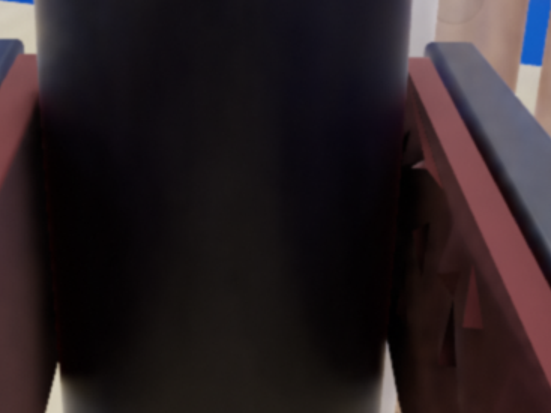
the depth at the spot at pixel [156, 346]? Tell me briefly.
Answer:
Maybe 6.3 cm.
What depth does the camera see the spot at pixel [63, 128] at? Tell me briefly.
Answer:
About 6.0 cm.
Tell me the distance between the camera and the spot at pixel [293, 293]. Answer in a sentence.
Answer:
It's 6.2 cm away.
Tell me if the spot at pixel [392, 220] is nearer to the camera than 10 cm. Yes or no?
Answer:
yes
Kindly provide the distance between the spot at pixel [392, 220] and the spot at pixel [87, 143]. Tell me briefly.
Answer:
~2.1 cm
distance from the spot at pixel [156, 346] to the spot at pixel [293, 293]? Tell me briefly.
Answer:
Estimated: 0.9 cm.
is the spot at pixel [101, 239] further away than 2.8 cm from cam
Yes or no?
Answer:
yes
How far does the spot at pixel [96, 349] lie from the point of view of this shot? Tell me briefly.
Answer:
6.6 cm from the camera.
